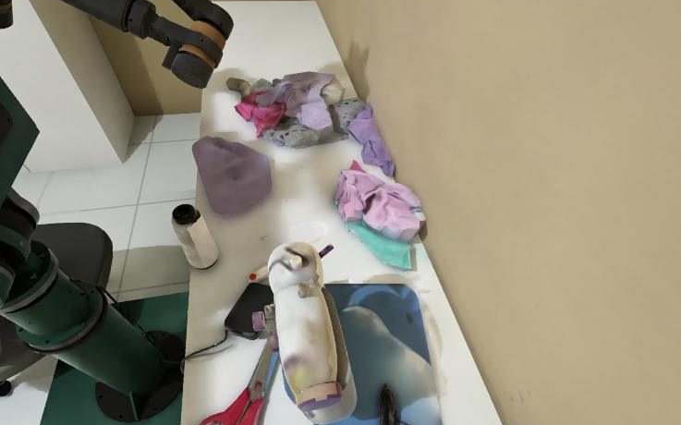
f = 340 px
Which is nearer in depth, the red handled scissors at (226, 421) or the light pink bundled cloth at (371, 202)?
The red handled scissors.
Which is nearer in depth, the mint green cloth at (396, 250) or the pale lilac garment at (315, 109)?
The mint green cloth.
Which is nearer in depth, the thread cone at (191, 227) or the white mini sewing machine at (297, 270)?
The white mini sewing machine.
